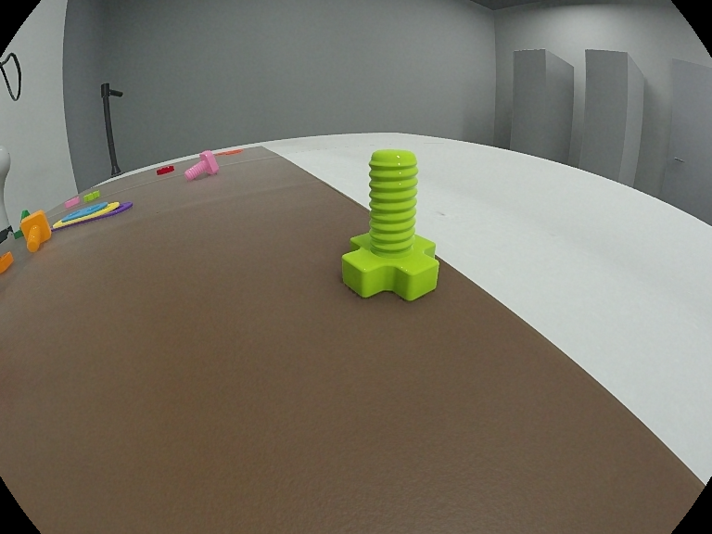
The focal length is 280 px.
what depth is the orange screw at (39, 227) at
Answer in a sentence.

The camera is separated from the orange screw at (39, 227) by 214mm.

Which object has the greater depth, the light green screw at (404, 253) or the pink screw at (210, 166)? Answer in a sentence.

Comparing the light green screw at (404, 253) with the pink screw at (210, 166), the object at greater depth is the pink screw.

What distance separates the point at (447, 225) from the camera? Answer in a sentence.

The z-distance from the camera to the point at (447, 225) is 194mm.

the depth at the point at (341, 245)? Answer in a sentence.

The camera is separated from the point at (341, 245) by 164mm.

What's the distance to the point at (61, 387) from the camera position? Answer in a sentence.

Relative to the camera, the point at (61, 387) sits at a depth of 62mm.

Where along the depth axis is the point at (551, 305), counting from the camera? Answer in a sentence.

The scene depth at the point at (551, 305) is 109mm.

